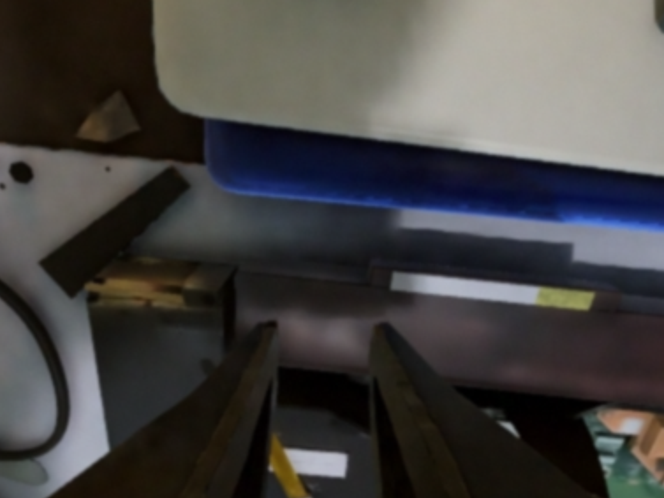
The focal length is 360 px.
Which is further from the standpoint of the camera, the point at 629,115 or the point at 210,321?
the point at 210,321

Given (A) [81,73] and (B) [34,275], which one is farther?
(B) [34,275]

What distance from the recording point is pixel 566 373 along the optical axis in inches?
5.81

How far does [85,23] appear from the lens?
0.14 m

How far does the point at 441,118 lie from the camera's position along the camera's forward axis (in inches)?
3.69

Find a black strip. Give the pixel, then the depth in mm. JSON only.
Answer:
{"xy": [108, 238], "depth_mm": 159}

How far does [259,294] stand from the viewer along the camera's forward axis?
139mm

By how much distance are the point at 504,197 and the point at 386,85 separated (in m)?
0.06

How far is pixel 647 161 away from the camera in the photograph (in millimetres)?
96

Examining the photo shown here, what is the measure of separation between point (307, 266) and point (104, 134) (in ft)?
0.33

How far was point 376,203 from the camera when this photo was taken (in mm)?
132

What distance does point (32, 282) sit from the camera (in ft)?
0.56

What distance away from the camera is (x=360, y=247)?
163mm

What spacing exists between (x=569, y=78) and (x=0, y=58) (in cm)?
20.3

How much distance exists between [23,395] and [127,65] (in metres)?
0.18

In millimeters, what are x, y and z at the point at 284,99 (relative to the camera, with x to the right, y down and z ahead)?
(-13, -38, 93)

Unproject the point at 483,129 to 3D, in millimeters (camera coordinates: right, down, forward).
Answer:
(38, -30, 94)

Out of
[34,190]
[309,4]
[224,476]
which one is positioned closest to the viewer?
[224,476]
